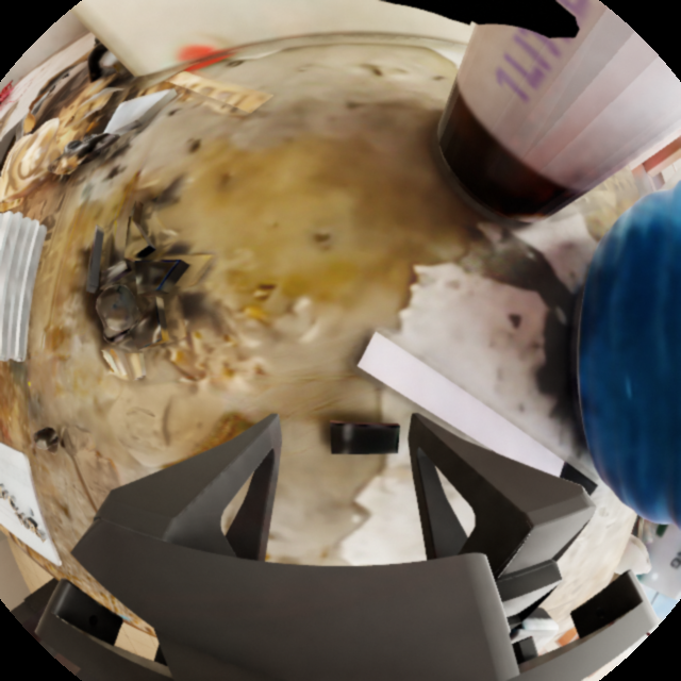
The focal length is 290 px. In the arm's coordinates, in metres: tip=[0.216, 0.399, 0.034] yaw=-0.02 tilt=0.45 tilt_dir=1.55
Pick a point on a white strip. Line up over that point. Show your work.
White strip: at (435, 385)
Spot straight below the gripper: (344, 416)
Offset right in the image ≈ 0.044 m
Offset up in the image ≈ 0.014 m
Image right, in the arm's axes = (cos(yaw), sin(yaw)) = (cos(-0.02), sin(-0.02)) = (1.000, -0.020)
Image up, in the arm's axes = (-sin(yaw), cos(yaw)) = (0.020, 1.000)
Move = offset right · image right + offset up · image up = 0.044 · (1.000, -0.020) + 0.014 · (0.020, 1.000) = (0.044, 0.013) m
New position = tip + move = (0.216, 0.399) + (0.044, 0.013) = (0.260, 0.412) m
Distance to move = √(0.044² + 0.013²) = 0.046 m
Lined up before the move (within 0.02 m)? 0.046 ≥ 0.02, so no
